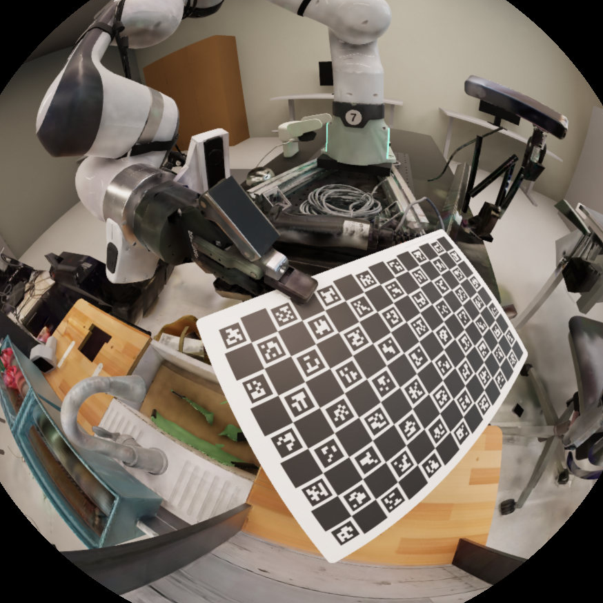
depth of the spot at pixel (123, 497) ... 15.3 cm
viewer distance to the black cylinder seen at (323, 236) ... 35.0 cm
the green towel seen at (219, 453) vs the gray faucet seen at (85, 388) depth delta ... 21.1 cm
camera range to the spot at pixel (346, 525) ... 11.2 cm
range to the spot at pixel (170, 523) ... 21.0 cm
farthest of the spot at pixel (230, 408) and the spot at pixel (441, 268) ... The spot at pixel (230, 408)
